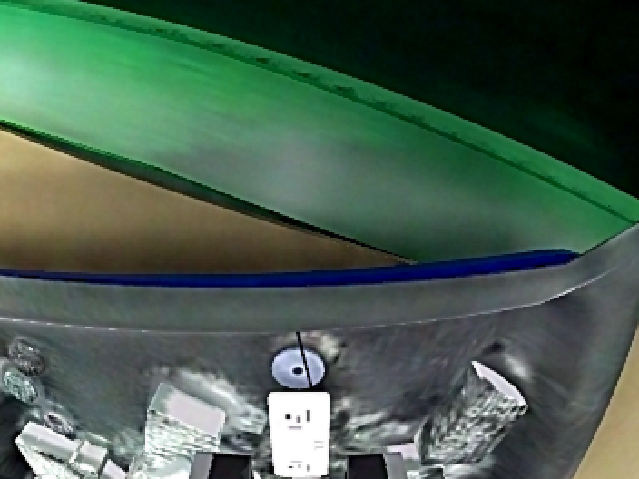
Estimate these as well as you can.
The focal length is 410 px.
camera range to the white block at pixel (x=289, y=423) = 0.118 meters
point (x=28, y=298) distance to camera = 0.081 meters
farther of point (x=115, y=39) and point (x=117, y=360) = point (x=117, y=360)
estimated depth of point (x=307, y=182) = 0.111 meters
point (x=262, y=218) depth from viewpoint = 0.113 meters
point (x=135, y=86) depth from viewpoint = 0.099 meters
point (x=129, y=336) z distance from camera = 0.116 meters
